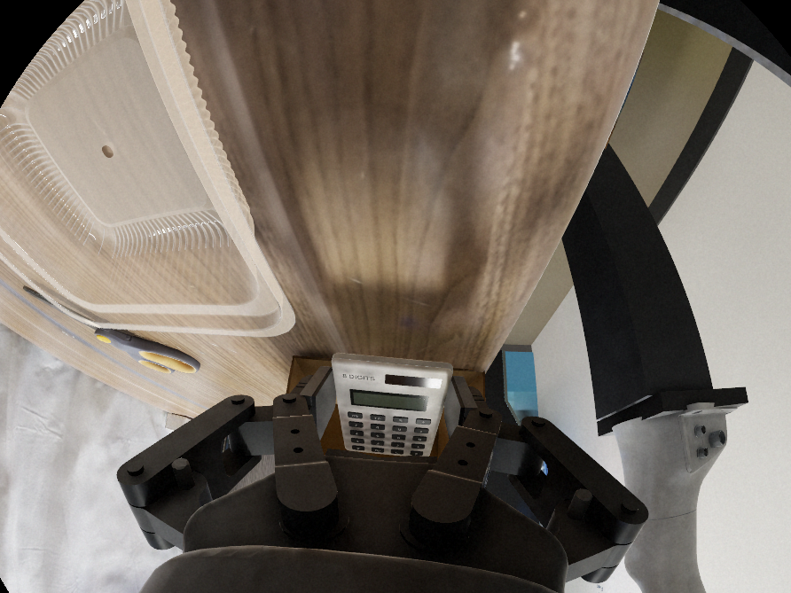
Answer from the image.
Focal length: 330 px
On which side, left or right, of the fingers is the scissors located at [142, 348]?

left

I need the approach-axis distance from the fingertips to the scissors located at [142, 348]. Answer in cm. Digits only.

8.1

